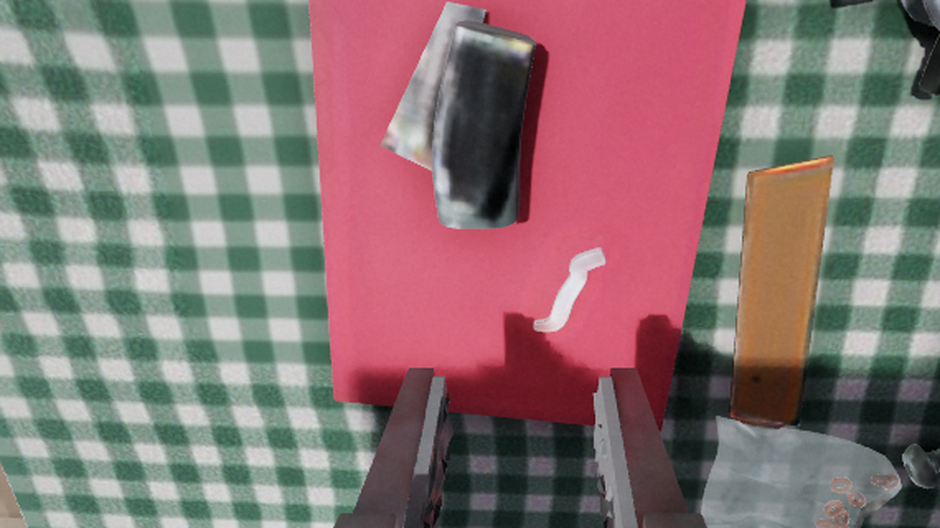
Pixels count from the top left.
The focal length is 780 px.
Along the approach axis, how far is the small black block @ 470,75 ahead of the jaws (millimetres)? Approximately 42 millimetres
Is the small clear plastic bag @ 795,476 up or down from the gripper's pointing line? Down
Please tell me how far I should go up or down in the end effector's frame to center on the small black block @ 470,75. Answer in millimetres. Up 49 millimetres
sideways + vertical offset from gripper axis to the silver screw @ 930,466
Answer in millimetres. Right 107 millimetres, then down 55 millimetres
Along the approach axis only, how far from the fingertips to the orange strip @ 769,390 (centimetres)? Approximately 6.0 centimetres
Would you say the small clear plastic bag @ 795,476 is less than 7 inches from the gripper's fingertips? Yes
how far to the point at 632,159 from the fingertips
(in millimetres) Approximately 68 millimetres
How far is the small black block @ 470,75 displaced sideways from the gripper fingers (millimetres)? Left 10 millimetres
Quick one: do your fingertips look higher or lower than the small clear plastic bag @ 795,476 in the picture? Higher
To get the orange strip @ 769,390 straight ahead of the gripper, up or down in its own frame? Down
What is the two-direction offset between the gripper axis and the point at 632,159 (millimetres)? Right 24 millimetres, then up 27 millimetres
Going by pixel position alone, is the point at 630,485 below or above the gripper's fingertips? Below
